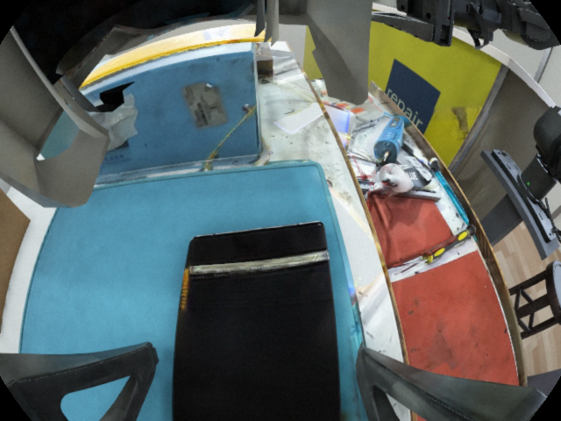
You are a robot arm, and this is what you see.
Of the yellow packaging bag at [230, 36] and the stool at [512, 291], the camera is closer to the yellow packaging bag.
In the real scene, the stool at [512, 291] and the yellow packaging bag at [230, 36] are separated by 1490 mm, point to point.
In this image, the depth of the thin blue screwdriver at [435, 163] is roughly 250 mm.
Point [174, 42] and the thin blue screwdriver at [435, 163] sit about 327 mm from each other.
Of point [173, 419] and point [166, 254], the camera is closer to point [173, 419].
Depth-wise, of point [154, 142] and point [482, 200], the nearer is point [154, 142].
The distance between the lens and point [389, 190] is 215 mm.
